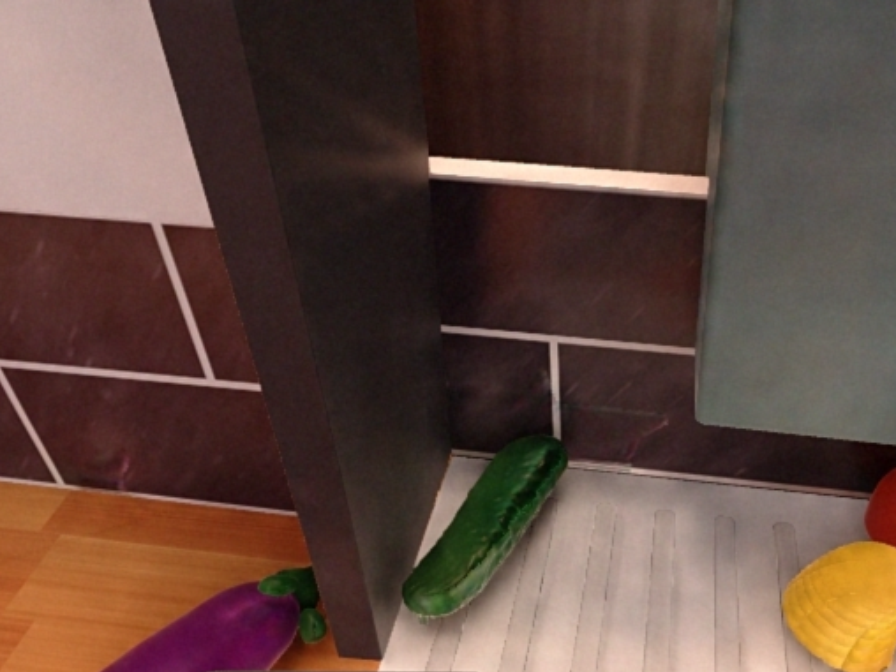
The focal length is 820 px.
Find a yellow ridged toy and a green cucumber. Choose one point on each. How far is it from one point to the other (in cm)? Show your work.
Yellow ridged toy: at (881, 579), depth ≈ 19.7 cm
Green cucumber: at (508, 477), depth ≈ 23.7 cm
Offset across the image ≈ 9.4 cm
Depth offset = 23.7 - 19.7 = 4.0 cm
Total distance = √(offset across the image² + depth offset²) = √(9.4² + 4.0²) = 10.2 cm
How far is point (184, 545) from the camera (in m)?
0.24
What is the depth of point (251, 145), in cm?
12.0
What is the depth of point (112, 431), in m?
0.23
